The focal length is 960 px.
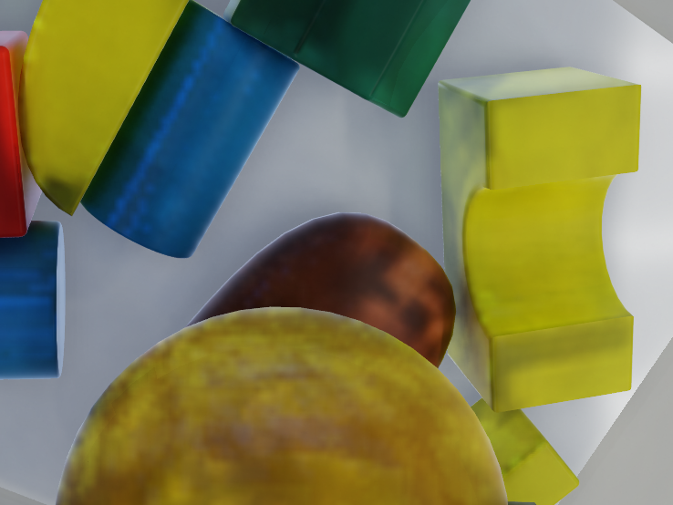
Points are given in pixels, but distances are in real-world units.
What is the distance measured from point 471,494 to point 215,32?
85 mm

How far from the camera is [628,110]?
0.565ft

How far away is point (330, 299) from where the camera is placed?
17.8 centimetres

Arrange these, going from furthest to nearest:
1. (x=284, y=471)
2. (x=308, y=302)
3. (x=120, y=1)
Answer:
(x=308, y=302), (x=120, y=1), (x=284, y=471)

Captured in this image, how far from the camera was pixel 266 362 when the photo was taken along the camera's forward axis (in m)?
0.14

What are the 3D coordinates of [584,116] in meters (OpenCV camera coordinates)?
(0.044, -0.024, 0.171)

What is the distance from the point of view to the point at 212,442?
0.434 ft

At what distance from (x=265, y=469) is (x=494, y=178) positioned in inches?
2.74

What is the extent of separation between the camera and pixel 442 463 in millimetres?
135

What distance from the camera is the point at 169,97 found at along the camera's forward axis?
0.16 meters

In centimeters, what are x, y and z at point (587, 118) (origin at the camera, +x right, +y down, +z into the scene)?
(4.5, -2.4, 17.1)

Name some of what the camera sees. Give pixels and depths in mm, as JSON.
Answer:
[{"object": "yellow arch", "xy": [532, 221], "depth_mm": 190}, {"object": "half round yellow block", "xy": [66, 127], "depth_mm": 156}]

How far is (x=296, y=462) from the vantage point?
0.13 meters

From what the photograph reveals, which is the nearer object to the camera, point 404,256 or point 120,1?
point 120,1

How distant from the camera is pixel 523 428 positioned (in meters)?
0.20

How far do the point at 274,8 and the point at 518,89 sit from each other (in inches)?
1.90

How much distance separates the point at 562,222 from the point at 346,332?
0.07 meters
